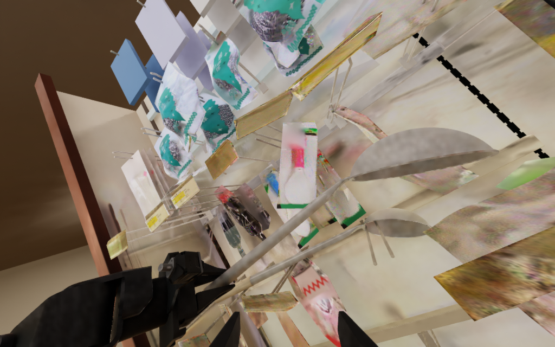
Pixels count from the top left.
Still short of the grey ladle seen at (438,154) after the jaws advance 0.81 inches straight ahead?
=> yes
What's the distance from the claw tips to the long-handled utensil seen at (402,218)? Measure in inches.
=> roughly 12.4 inches
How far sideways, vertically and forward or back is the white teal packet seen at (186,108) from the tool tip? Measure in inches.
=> left: 7.6 inches, up: 7.0 inches, forward: 11.3 inches
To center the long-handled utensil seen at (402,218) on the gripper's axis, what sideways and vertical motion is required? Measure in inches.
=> right: 8.9 inches, down: 1.3 inches
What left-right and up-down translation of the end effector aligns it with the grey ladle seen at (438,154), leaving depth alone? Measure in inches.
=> right: 4.6 inches, up: 3.7 inches
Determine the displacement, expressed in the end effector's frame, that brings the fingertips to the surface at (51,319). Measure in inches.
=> left: 8.7 inches, down: 2.5 inches, forward: 2.2 inches
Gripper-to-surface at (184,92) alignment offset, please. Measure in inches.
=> left: 7.9 inches, up: 8.3 inches
